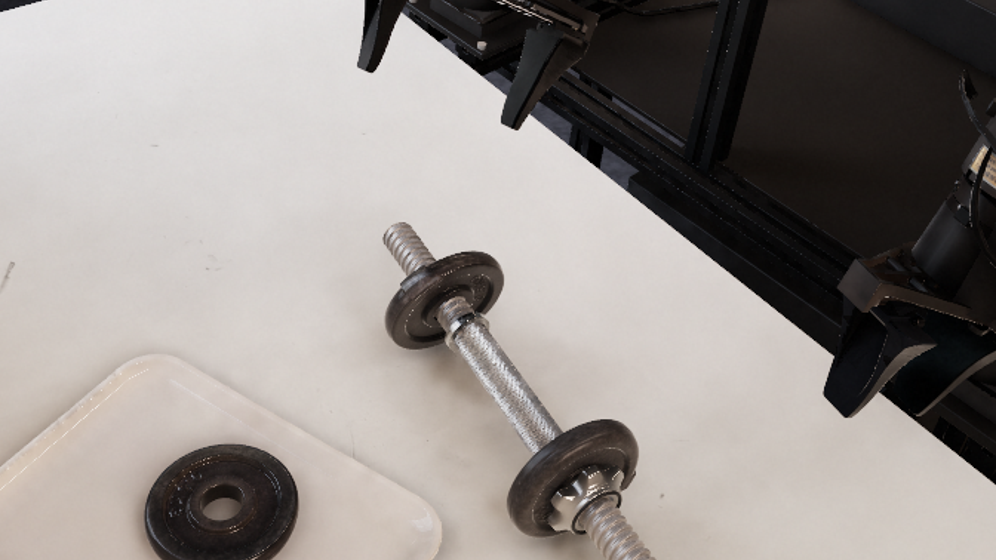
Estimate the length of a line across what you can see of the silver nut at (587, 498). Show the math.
Actual span ≈ 5.5 cm
Opposite edges: (552, 528), (622, 471)
Span in the image = √((622 - 552)² + (528 - 471)²) = 90 px
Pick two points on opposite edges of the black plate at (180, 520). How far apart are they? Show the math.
Actual span ≈ 9.3 cm
Opposite edges: (143, 512), (297, 512)
Span in the image = 297 - 143 = 154 px
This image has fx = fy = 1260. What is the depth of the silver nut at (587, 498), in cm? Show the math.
Distance = focal length × actual span / span in the image = 1260 × 5.5 / 90 = 77.0 cm
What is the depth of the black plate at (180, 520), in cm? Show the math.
Distance = focal length × actual span / span in the image = 1260 × 9.3 / 154 = 76.1 cm
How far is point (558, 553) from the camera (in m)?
0.807
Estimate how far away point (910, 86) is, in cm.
132.1
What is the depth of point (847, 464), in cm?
89.1
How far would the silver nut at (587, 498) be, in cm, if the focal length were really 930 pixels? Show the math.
Distance = focal length × actual span / span in the image = 930 × 5.5 / 90 = 56.8 cm
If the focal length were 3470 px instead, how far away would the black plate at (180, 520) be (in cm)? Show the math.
Distance = focal length × actual span / span in the image = 3470 × 9.3 / 154 = 209.6 cm
